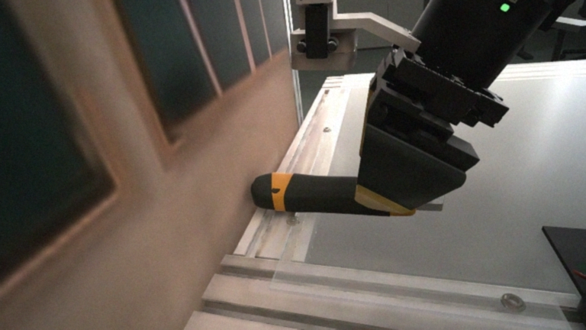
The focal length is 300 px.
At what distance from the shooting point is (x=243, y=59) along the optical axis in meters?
0.26

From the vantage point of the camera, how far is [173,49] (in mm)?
174

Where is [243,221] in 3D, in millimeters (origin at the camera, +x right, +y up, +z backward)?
(-45, -51, -272)

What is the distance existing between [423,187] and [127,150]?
0.511 feet

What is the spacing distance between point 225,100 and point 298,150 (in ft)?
0.56

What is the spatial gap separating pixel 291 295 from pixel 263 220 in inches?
3.58

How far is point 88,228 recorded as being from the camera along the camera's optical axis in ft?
0.41

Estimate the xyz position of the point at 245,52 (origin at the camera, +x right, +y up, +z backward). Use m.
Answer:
(-0.043, 0.102, -0.268)

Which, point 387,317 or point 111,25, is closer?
point 111,25

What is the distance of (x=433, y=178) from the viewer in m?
0.16

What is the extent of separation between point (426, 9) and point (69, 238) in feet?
0.69

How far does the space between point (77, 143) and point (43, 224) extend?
0.106 feet

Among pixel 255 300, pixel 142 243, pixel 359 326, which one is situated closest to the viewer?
pixel 142 243

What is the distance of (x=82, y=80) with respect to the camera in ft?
0.40

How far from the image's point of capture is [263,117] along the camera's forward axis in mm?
314

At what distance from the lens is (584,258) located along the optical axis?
18.8cm

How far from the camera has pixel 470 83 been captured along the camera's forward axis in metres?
0.16

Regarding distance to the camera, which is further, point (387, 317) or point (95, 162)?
point (387, 317)

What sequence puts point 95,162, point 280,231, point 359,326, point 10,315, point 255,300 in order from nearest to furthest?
1. point 10,315
2. point 95,162
3. point 359,326
4. point 255,300
5. point 280,231

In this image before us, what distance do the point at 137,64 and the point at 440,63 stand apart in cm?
15.9

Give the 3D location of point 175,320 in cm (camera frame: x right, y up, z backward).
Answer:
(-7.2, -9.5, -18.0)

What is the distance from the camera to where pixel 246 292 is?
20.7 cm
